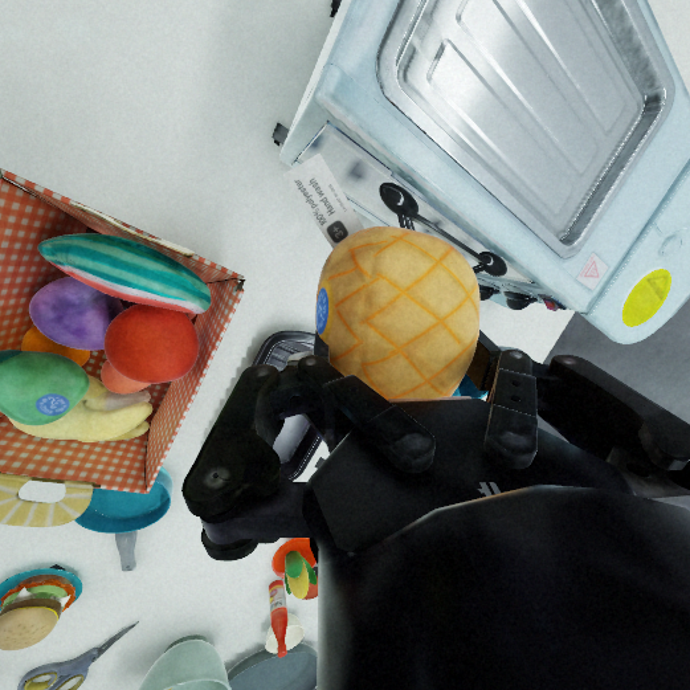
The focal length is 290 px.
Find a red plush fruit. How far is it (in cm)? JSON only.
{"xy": [164, 337], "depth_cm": 26.8}
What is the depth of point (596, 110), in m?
0.23
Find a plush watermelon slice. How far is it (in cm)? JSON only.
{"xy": [125, 270], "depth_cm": 24.2}
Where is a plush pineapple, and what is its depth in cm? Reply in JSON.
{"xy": [409, 313], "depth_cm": 11.6}
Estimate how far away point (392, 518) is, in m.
0.06
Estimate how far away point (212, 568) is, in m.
0.53
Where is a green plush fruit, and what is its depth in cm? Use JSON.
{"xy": [36, 376], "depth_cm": 25.2}
